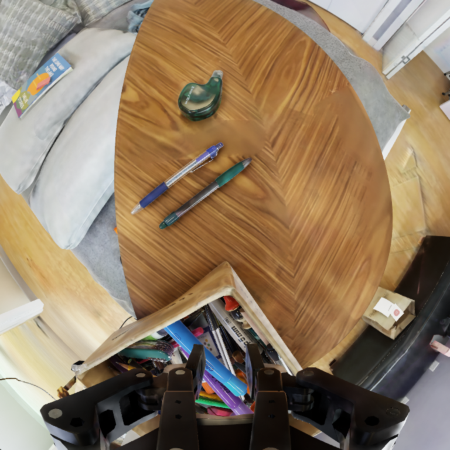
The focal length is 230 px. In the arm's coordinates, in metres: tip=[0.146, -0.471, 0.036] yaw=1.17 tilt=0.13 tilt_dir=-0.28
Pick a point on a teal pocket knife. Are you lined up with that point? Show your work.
Teal pocket knife: pixel (160, 352)
Where the gripper would land: (224, 311)
Error right in the picture: about -0.066 m
Error up in the picture: about -0.042 m
Picture right, in the arm's axes = (cos(yaw), sin(yaw)) = (cos(1.17), sin(1.17)) = (0.390, 0.921)
Picture up, in the arm's axes = (-sin(yaw), cos(yaw)) = (-0.921, 0.390)
Move = error right * picture right + error up * picture up = -0.066 * (0.390, 0.921) + (-0.042) * (-0.921, 0.390) = (0.013, -0.077) m
Goal = tip + move = (0.146, -0.471) + (0.013, -0.077) = (0.159, -0.548) m
Distance to move = sqrt(0.013^2 + (-0.077)^2) = 0.078 m
Lined up (within 0.02 m)? 0.078 >= 0.02, so no
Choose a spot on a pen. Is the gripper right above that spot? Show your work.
Pen: pixel (238, 166)
Where the gripper would land: (224, 311)
Error right in the picture: about 0.017 m
Error up in the picture: about 0.156 m
Picture right, in the arm's axes = (cos(yaw), sin(yaw)) = (cos(1.17), sin(1.17)) = (0.390, 0.921)
Picture up, in the arm's axes = (-sin(yaw), cos(yaw)) = (-0.921, 0.390)
Move = error right * picture right + error up * picture up = 0.017 * (0.390, 0.921) + 0.156 * (-0.921, 0.390) = (-0.137, 0.076) m
Goal = tip + move = (0.146, -0.471) + (-0.137, 0.076) = (0.009, -0.395) m
Distance to move = sqrt((-0.137)^2 + 0.076^2) = 0.157 m
Lined up (within 0.02 m)? 0.157 >= 0.02, so no
